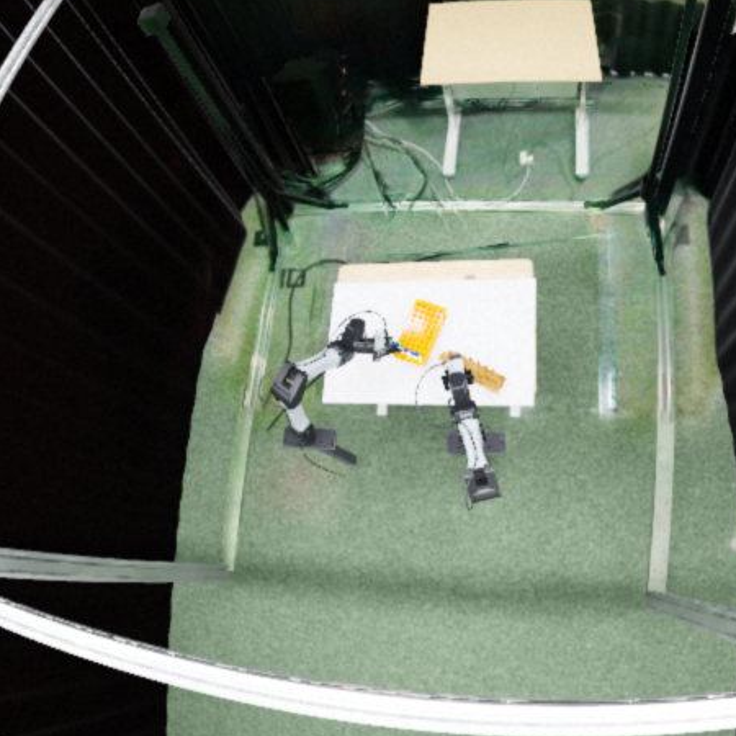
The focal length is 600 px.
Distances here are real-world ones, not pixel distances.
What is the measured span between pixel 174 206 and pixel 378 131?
4.397ft

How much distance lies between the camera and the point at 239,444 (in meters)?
2.90

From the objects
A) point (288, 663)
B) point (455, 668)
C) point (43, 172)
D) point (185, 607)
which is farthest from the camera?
point (185, 607)

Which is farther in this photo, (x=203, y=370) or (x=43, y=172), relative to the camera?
(x=203, y=370)

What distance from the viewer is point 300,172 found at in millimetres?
3322

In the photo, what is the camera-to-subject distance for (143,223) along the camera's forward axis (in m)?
2.49

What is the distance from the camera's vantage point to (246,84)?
262.6 cm

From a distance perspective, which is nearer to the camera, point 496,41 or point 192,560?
point 496,41

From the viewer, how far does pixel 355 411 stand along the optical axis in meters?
2.83

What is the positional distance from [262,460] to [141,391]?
2.215ft

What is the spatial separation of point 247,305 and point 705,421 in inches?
93.99

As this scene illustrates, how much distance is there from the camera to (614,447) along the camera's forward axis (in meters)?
2.47

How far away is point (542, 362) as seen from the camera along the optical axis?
2.67 metres

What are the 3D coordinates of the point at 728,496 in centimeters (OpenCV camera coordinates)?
(158.3, 58.8, 225.6)

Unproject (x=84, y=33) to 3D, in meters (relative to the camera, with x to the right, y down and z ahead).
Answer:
(-1.113, -1.236, 1.840)

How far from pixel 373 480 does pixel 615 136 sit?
2.27 m

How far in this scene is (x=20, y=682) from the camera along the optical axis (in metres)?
1.71

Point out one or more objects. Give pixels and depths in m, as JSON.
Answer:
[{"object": "orange plastic test tube rack", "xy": [422, 324], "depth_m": 2.229}]
